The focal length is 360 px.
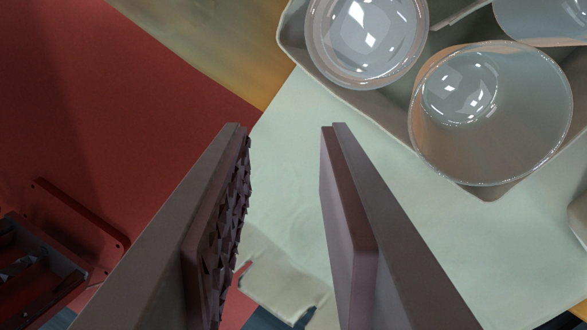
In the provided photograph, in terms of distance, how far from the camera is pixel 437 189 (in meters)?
0.200

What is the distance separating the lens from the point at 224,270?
6.1 centimetres

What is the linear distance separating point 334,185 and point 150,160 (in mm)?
437

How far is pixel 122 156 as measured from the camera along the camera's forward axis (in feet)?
1.534

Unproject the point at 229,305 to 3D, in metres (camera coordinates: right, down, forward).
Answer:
(-0.090, 0.196, 0.507)

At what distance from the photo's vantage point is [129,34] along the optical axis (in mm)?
405

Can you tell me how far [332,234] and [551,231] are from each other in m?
0.181

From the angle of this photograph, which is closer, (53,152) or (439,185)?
(439,185)

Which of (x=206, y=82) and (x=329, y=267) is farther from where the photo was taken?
(x=206, y=82)

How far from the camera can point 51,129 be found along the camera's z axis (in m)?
0.485

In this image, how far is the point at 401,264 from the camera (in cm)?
4.0

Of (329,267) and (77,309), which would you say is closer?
(329,267)

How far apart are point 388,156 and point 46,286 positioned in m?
0.500

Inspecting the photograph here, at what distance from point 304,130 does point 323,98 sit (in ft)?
0.071

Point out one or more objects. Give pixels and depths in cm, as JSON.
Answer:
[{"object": "clear cup", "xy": [467, 106], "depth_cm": 17.1}]

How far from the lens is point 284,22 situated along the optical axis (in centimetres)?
13.5

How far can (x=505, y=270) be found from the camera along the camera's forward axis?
0.675 ft

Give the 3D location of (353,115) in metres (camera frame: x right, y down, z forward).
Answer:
(0.033, -0.027, 0.199)
